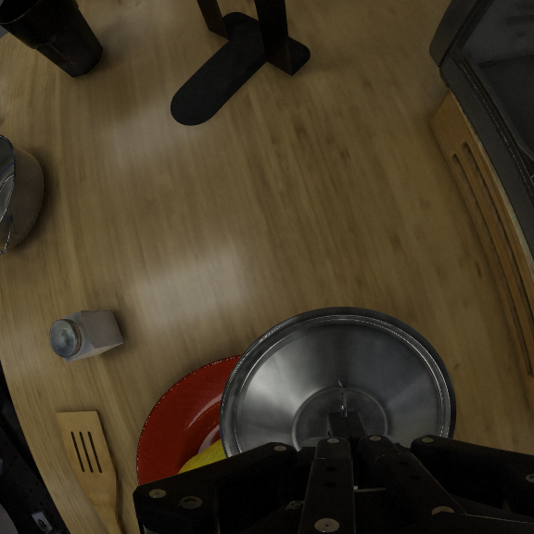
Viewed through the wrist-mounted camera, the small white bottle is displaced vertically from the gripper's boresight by 29 millimeters up.
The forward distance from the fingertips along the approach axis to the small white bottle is 71 millimeters.
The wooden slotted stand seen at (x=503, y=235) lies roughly 209 millimeters from the fingertips.
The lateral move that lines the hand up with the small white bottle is 199 millimeters left.
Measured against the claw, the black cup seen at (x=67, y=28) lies left.
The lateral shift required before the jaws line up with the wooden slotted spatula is 236 millimeters left.
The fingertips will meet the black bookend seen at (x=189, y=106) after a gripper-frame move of 132 millimeters left, 251 millimeters up and 138 millimeters forward.
